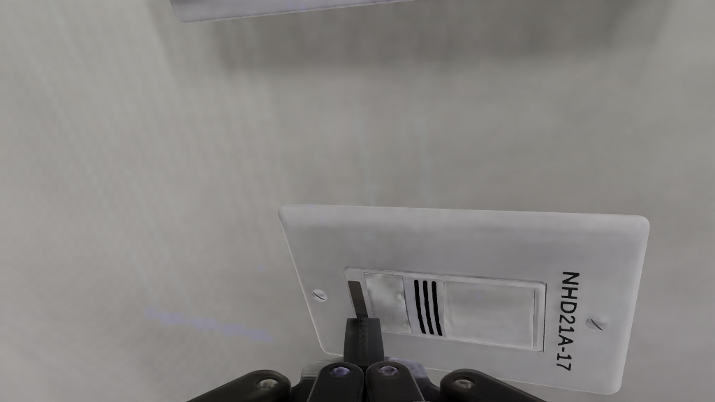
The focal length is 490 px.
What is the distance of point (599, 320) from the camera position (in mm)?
155

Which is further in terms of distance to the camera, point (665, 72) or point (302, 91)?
point (302, 91)

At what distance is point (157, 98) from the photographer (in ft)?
0.543

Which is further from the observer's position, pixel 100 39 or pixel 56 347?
pixel 56 347

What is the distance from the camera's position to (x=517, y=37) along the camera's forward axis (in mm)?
120

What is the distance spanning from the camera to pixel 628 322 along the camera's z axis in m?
0.155

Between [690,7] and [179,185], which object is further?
[179,185]

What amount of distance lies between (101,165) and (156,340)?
0.368ft

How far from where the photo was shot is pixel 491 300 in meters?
0.158

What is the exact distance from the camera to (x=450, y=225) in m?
0.153

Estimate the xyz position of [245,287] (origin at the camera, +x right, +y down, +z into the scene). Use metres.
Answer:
(-0.048, 0.037, 0.211)

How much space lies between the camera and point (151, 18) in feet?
0.487

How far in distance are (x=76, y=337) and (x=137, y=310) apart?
7.1 centimetres

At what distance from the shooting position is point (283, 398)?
11.7 centimetres

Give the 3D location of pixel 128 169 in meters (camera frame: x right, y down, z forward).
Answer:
(-0.089, -0.012, 0.190)

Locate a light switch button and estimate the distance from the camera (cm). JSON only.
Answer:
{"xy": [378, 289], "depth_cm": 17.6}

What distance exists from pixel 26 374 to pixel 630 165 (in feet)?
1.304

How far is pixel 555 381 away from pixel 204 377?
0.602 feet
